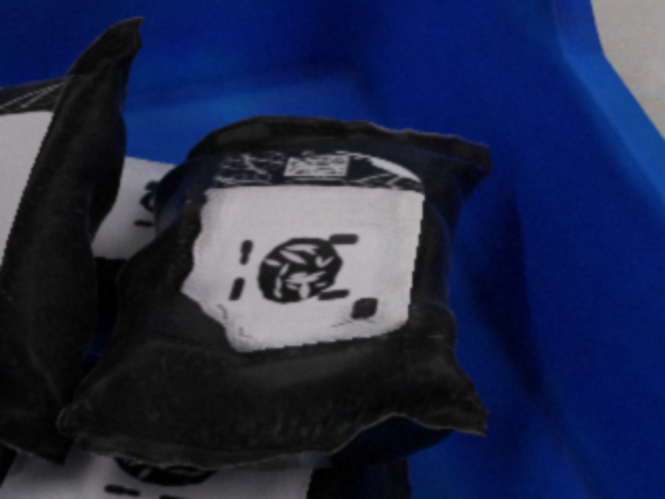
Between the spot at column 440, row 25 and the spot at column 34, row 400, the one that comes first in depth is the spot at column 34, row 400.
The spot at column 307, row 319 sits 48.5 centimeters from the camera.
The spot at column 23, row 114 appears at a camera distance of 52.7 centimeters.
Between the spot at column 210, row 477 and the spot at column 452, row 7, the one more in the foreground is the spot at column 210, row 477.
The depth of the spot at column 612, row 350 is 53.6 centimeters.
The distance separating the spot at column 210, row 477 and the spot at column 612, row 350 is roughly 10.8 centimeters.
